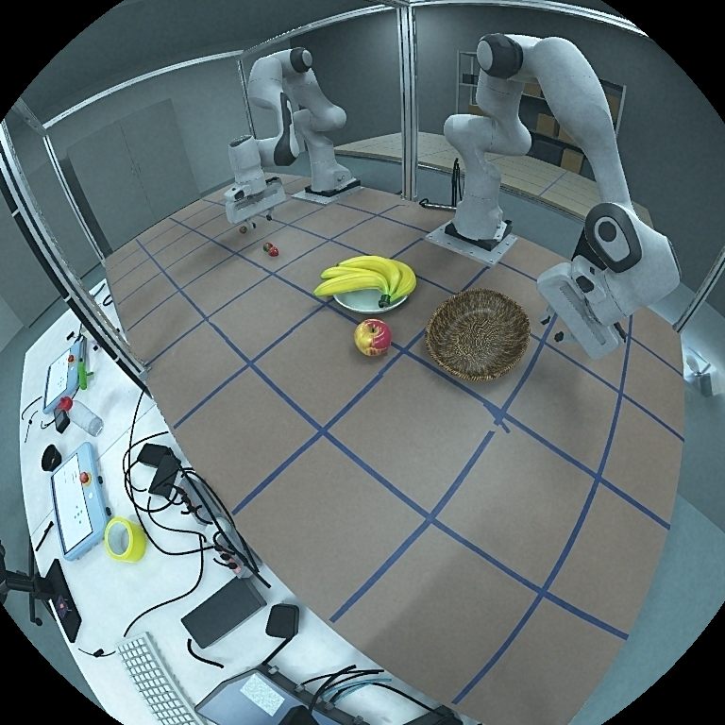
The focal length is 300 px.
depth reading for the water bottle at (x=89, y=423) (centimetres) = 58.0
distance from camera to the brown wicker basket at (x=483, y=350) (centimetres) = 61.5
point (x=572, y=120) depth estimate (centimetres) = 27.4
depth to the apple at (x=379, y=336) (centimetres) = 58.0
depth at the tape roll at (x=114, y=531) (centimetres) = 43.6
viewer distance to point (x=324, y=146) (centimetres) = 102.0
